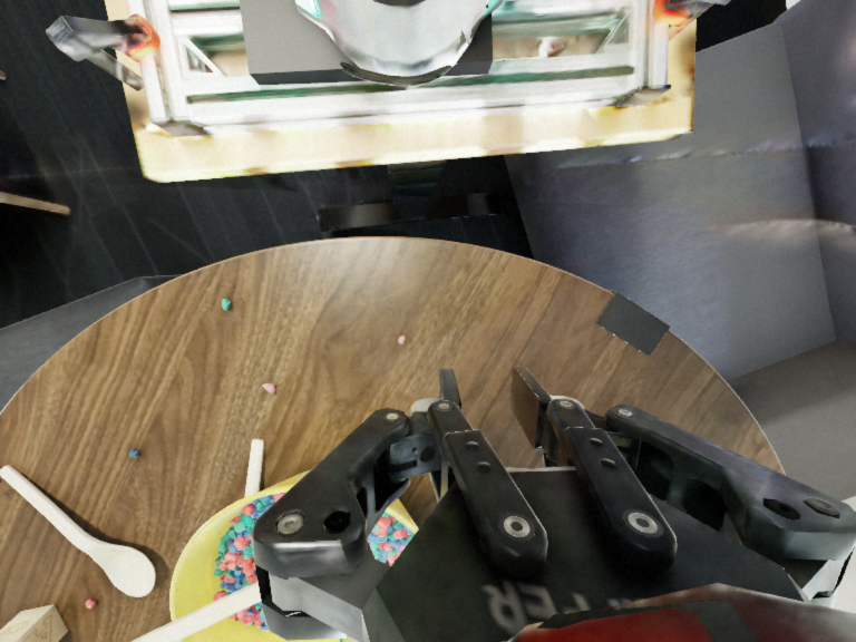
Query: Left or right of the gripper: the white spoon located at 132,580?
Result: Left
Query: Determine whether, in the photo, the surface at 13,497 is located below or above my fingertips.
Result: Below
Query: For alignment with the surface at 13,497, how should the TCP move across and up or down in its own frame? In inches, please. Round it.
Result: Left by 14in / down by 5in
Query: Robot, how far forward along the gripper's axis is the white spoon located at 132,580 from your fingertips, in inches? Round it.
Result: About 3in
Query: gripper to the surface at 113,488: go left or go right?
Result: Left
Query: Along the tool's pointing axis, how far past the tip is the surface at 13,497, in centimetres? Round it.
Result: About 8cm
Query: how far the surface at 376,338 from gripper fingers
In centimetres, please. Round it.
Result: About 11cm
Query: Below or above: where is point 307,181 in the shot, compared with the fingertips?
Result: Above
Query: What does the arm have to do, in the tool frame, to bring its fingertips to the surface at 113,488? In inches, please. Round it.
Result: Left by 11in / down by 5in / forward by 3in
